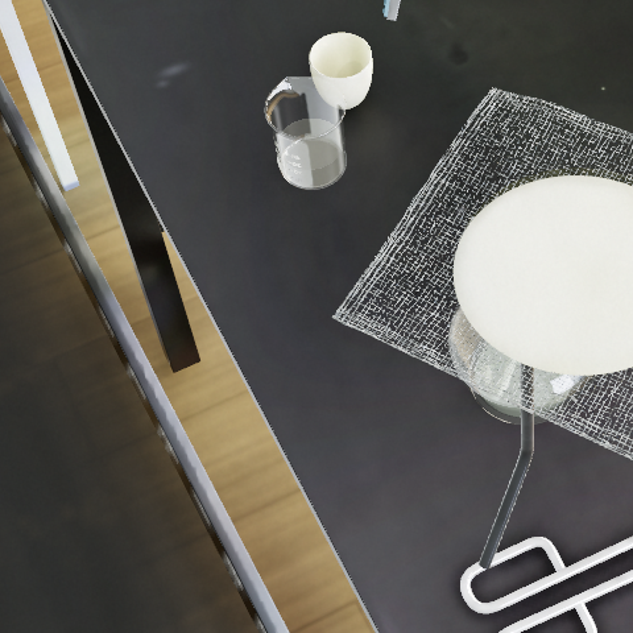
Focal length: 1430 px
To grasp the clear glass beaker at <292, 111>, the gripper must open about 0.046 meters.
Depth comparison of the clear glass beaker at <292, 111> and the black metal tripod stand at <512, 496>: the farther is the clear glass beaker.
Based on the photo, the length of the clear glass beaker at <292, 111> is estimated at 0.075 meters.
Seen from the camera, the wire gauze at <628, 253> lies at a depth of 0.592 meters.
